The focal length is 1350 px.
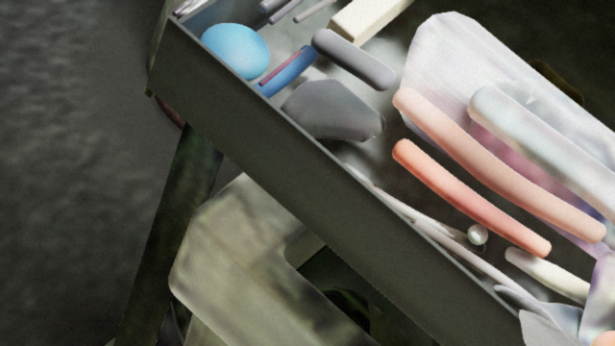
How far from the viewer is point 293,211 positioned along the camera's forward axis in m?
0.67

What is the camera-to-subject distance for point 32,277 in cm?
141.2

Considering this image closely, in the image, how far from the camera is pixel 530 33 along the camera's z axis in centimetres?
79.5

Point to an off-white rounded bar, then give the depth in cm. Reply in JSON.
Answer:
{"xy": [543, 271], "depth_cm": 64.3}

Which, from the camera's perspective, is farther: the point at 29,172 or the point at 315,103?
the point at 29,172

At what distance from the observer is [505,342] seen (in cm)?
61.7

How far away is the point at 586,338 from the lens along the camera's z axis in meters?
0.60

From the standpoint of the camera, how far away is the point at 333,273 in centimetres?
121.2

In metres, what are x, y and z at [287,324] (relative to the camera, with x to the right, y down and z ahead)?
(-0.013, 0.102, 0.910)

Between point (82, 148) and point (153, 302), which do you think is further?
point (82, 148)

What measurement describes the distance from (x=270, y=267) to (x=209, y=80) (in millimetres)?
288

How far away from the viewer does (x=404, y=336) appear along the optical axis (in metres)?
0.94

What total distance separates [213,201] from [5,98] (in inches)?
26.38

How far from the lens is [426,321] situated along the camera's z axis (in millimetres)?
645

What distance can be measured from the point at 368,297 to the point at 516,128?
577 millimetres

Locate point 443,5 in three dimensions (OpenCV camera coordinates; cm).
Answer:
(7.9, -9.7, 78.5)

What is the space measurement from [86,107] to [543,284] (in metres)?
0.98

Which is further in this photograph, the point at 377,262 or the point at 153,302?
the point at 153,302
